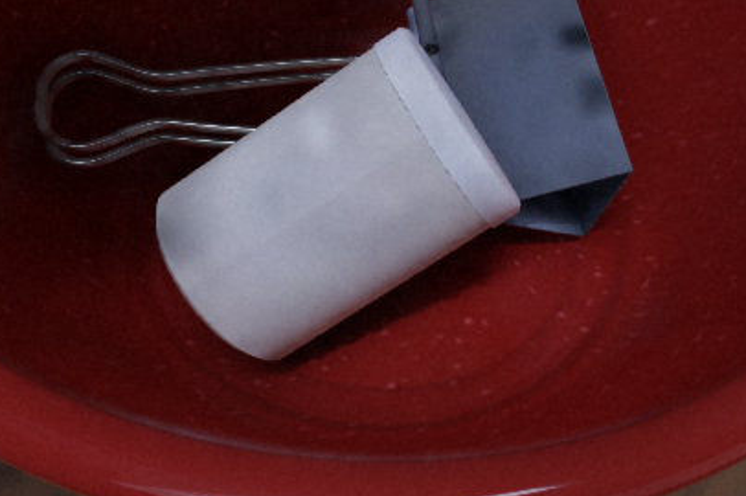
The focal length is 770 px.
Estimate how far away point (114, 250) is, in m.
0.137
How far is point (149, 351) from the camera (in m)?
0.123
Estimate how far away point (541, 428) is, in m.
0.113
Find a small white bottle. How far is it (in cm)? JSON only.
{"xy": [269, 226], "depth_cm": 10.8}
